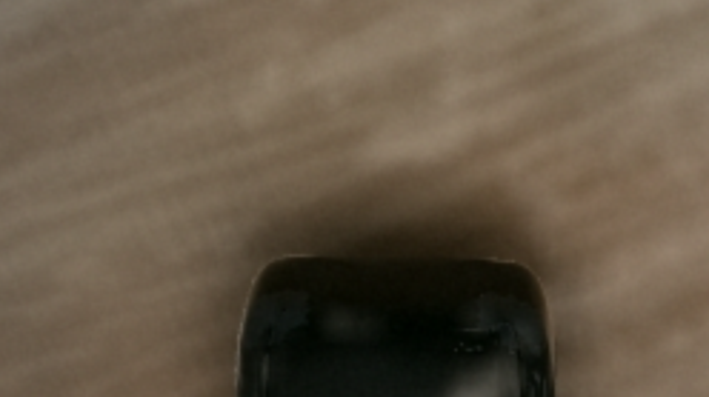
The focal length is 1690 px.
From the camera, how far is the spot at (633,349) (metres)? ~0.154 m
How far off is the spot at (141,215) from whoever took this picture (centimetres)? ~15.0 cm
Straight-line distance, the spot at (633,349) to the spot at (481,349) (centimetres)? ~2.2 cm
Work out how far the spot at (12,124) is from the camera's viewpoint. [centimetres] ~14.5 cm
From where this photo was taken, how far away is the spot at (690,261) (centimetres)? ~14.8 cm
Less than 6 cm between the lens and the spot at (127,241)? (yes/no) No
